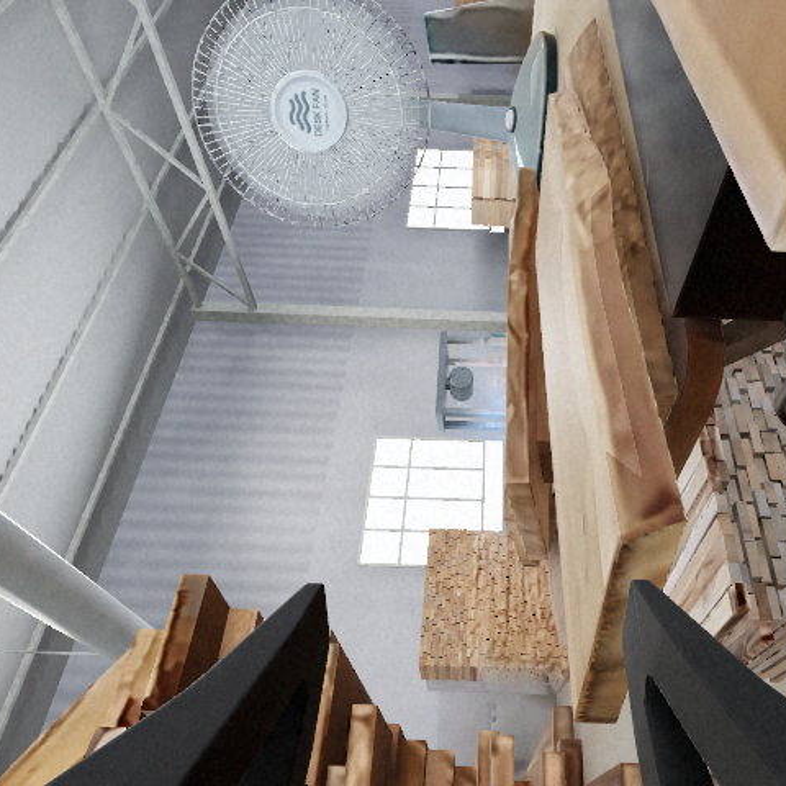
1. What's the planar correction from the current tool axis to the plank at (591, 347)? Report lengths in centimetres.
5.6 to the right, 4.5 down
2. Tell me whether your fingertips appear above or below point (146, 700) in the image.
above
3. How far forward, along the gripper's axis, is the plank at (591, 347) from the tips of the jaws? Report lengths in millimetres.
222
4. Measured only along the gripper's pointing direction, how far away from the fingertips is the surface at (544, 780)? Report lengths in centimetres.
20.8
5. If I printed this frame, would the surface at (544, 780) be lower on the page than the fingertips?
yes
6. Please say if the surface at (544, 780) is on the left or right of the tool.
right
